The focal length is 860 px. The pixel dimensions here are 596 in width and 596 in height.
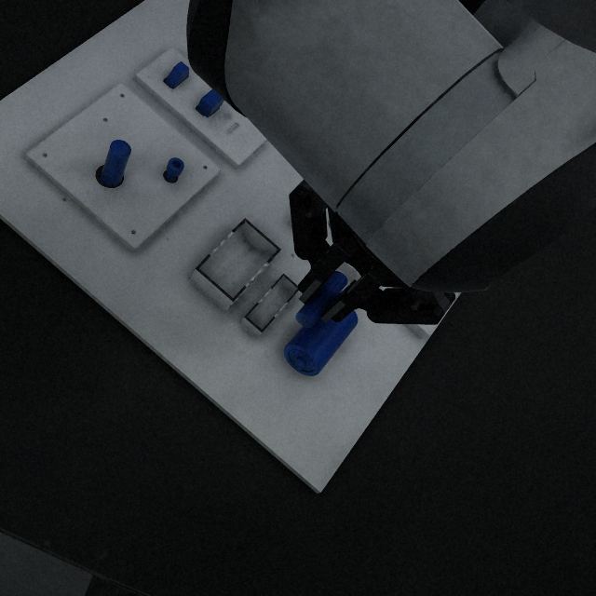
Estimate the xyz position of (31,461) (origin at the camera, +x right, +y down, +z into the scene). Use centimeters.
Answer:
(-17.9, 11.0, 57.8)

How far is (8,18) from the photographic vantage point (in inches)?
28.29

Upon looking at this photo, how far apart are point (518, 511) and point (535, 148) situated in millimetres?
461

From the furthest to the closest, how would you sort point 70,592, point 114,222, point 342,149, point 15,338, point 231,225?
1. point 70,592
2. point 231,225
3. point 114,222
4. point 15,338
5. point 342,149

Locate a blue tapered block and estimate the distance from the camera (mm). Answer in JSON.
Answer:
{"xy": [182, 73], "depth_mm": 723}

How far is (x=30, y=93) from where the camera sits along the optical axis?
688 mm

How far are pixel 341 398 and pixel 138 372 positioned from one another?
0.161 m

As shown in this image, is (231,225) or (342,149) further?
(231,225)

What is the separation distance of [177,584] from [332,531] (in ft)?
0.405

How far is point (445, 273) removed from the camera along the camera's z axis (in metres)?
0.336

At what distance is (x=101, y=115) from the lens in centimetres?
69.4

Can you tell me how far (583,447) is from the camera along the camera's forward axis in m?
0.759

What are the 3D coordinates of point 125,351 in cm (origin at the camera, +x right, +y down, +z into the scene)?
(-12.7, 4.0, 63.5)

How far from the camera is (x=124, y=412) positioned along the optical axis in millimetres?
616

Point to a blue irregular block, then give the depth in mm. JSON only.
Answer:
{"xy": [206, 107], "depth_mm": 726}

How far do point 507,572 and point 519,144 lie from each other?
0.462m

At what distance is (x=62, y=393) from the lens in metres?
0.605

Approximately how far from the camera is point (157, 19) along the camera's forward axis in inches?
30.31

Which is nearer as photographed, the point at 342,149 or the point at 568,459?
the point at 342,149
